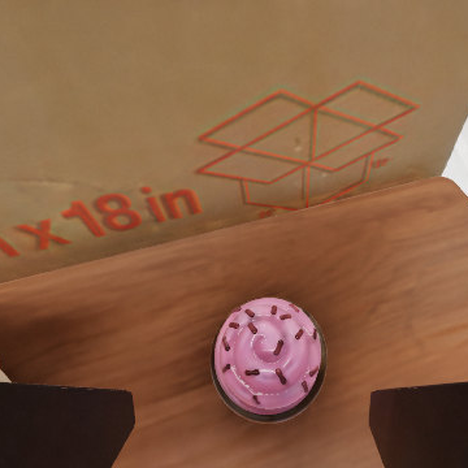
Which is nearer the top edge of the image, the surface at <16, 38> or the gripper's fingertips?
the surface at <16, 38>
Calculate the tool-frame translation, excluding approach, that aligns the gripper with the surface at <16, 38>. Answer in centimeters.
10.3 to the left, 12.4 up
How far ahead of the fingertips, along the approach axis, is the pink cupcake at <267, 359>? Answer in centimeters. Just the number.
1.7
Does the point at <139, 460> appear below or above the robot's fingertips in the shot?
below
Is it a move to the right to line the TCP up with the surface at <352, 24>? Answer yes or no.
yes
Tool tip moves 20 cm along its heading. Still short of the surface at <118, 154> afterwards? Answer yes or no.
no
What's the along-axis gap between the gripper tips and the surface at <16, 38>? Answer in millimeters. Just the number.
62
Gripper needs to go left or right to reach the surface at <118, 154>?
left
